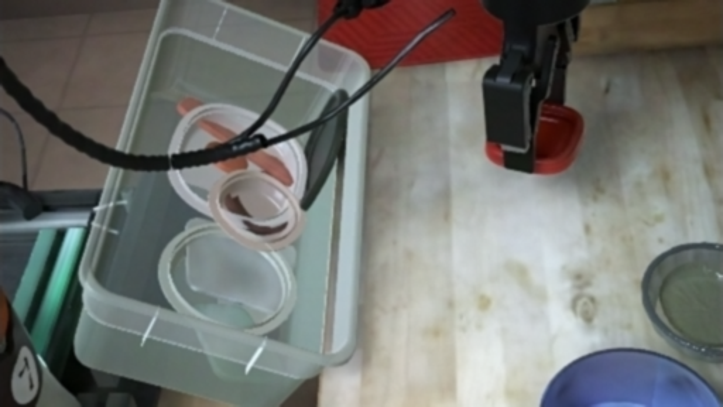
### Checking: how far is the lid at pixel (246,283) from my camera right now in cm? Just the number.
81.8

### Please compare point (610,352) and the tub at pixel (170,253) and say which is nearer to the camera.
point (610,352)

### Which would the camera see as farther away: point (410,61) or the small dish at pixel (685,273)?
point (410,61)

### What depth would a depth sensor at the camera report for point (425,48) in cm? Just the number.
94.7

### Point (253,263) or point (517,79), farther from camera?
point (253,263)

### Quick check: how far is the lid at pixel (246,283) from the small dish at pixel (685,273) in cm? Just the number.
33.7

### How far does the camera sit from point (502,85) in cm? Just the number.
62.9

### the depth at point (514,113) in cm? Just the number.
64.2

